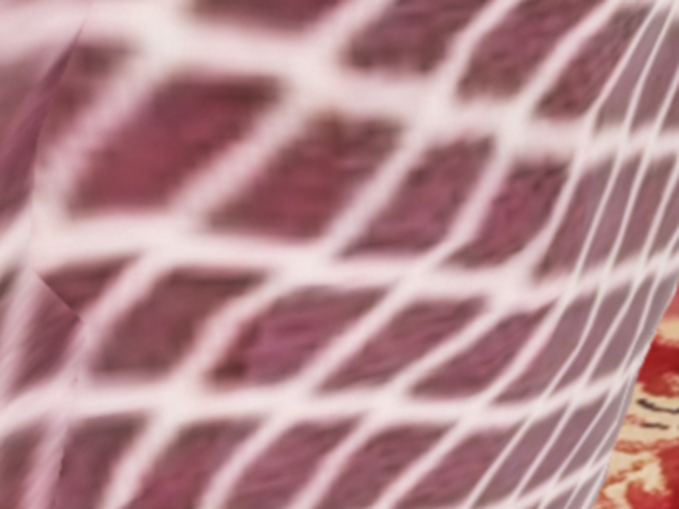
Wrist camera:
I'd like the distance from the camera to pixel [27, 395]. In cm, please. Its depth is about 10.5 cm.
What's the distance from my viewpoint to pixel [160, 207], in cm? It's about 10.1 cm away.
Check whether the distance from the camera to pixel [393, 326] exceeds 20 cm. no
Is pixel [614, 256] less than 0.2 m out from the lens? yes
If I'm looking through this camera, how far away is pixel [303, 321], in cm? 12.0 cm or so.
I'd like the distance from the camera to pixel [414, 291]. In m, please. Its depth is about 0.127 m.
